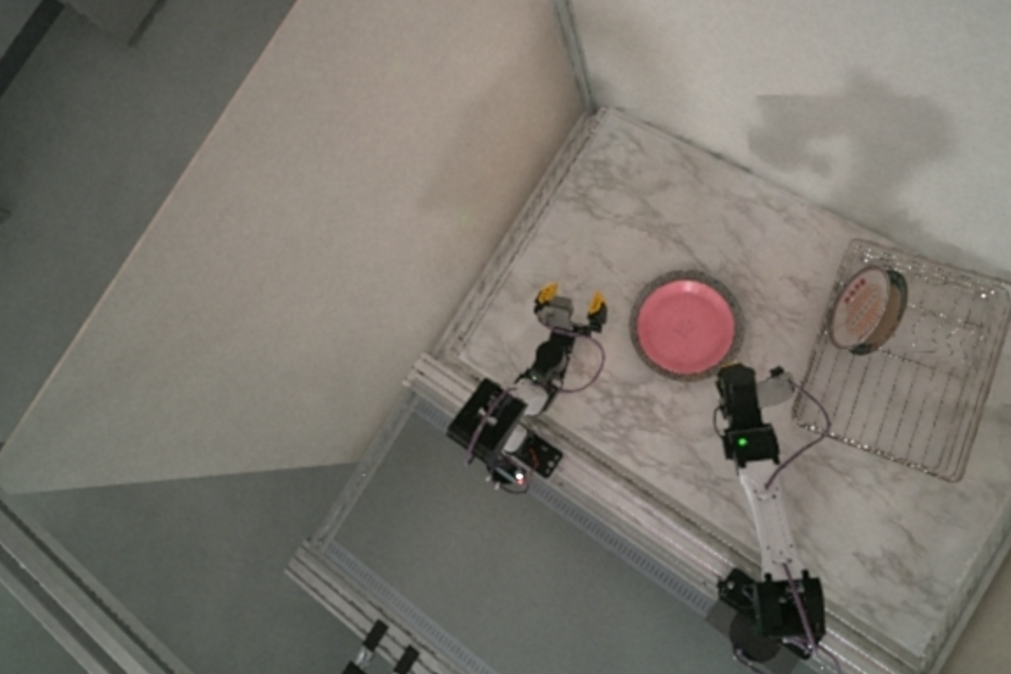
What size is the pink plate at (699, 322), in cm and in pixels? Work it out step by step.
Physical span ≈ 20.0 cm
Edge pixels: (637, 326), (733, 326)
Span in the image = 733 - 637 = 96 px
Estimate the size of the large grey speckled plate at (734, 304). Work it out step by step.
Physical span ≈ 24.5 cm
Edge pixels: (628, 327), (745, 327)
Span in the image = 745 - 628 = 117 px
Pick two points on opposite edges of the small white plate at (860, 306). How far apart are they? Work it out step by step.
Physical span ≈ 17.7 cm
Edge pixels: (838, 348), (879, 266)
Span in the image = sqrt((879 - 838)^2 + (348 - 266)^2) = 92 px
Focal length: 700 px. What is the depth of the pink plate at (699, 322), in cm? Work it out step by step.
Distance = focal length * physical span / span in the image = 700 * 20.0 / 96 = 145.8 cm
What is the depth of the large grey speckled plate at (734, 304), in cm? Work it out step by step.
Distance = focal length * physical span / span in the image = 700 * 24.5 / 117 = 146.6 cm
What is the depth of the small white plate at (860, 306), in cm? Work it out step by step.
Distance = focal length * physical span / span in the image = 700 * 17.7 / 92 = 134.7 cm
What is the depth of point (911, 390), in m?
1.421
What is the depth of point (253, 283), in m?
0.994
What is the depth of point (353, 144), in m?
1.027
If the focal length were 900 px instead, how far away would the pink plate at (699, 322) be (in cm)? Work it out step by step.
Distance = focal length * physical span / span in the image = 900 * 20.0 / 96 = 187.5 cm
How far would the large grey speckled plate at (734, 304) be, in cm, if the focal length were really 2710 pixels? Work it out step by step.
Distance = focal length * physical span / span in the image = 2710 * 24.5 / 117 = 567.5 cm
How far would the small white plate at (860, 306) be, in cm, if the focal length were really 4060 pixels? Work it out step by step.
Distance = focal length * physical span / span in the image = 4060 * 17.7 / 92 = 781.1 cm
